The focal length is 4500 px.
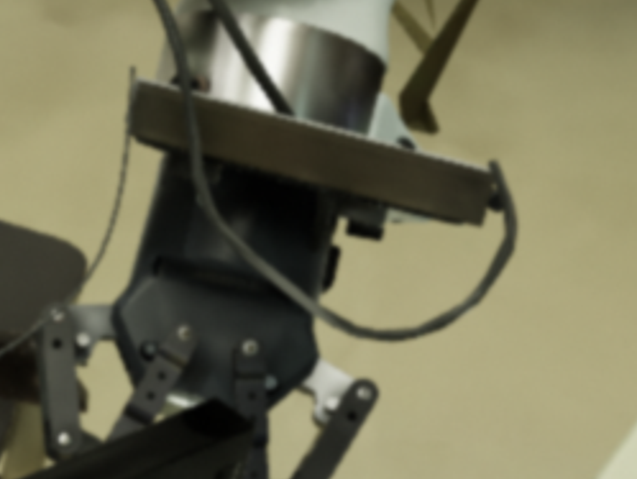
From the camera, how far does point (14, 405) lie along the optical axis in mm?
2070

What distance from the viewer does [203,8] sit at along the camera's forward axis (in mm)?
1757

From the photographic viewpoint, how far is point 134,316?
1.743 metres

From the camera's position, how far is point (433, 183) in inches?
66.16

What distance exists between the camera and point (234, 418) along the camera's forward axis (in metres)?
1.407

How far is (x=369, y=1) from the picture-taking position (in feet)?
5.793

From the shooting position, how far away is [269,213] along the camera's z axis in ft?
5.688

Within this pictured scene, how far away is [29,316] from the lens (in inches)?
84.29

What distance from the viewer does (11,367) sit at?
2.031 metres
